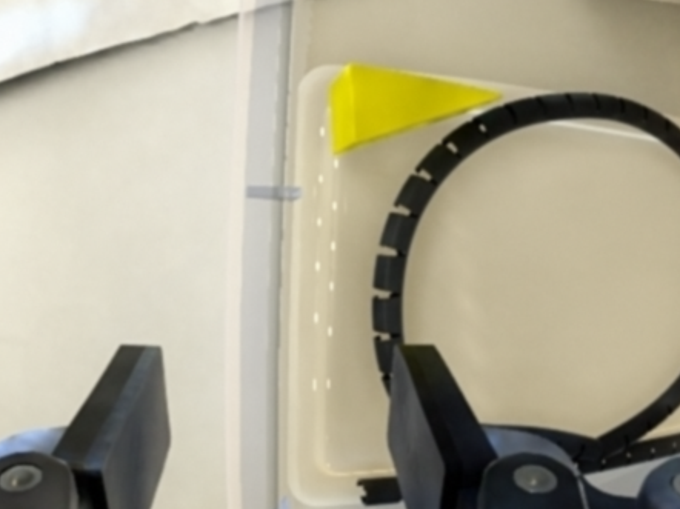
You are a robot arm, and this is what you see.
I need to point straight at the black cable wrap at (645, 423). How much left/right, how much up/down? -> Right: 15.7cm, then down: 7.4cm.
How far sideways must you move the gripper to be aligned with the yellow wedge at (371, 108)? -> Right: 2.6cm.
For a straight-on approach to the surface at (176, 475), what lateral and vertical repositioning does the gripper need first? -> Left: 3.9cm, then down: 7.8cm.
